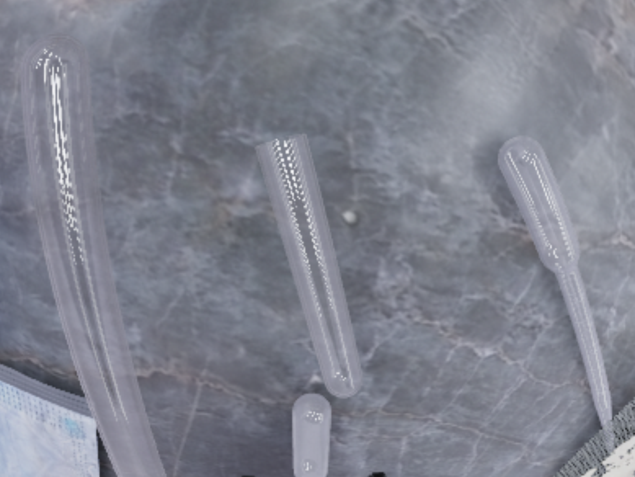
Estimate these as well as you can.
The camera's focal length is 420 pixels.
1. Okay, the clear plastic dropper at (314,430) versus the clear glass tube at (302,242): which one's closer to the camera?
That's the clear glass tube.
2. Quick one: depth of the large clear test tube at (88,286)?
I'd estimate 10 cm.
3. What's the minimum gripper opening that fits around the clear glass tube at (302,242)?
About 1 cm, judging by the image.
